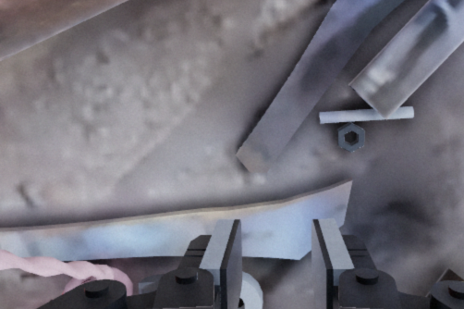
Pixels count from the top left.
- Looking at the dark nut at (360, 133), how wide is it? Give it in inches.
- 0.5 in
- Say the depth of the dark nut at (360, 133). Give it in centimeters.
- 27.0 cm
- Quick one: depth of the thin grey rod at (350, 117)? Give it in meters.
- 0.269 m
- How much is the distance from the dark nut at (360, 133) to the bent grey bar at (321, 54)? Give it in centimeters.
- 4.7 cm
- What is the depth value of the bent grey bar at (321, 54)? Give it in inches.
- 10.5 in
